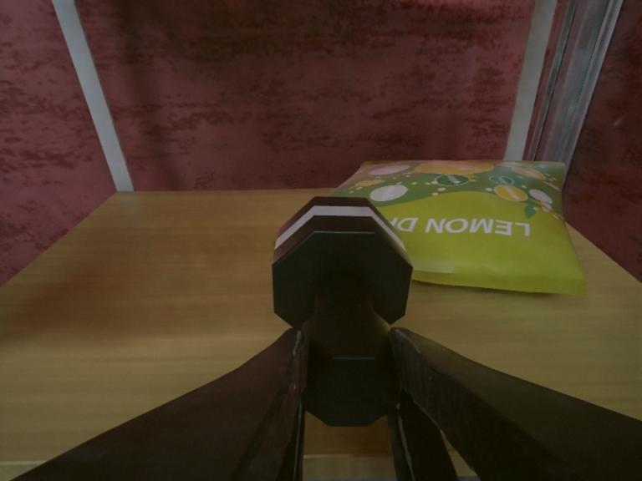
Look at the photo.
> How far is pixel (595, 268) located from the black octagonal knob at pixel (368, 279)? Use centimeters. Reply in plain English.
Around 14.1 cm, point to point.
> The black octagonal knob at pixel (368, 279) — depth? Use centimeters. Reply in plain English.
Around 10.7 cm.
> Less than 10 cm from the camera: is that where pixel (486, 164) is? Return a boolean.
false
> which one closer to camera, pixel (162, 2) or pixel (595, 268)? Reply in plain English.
Looks like pixel (595, 268).
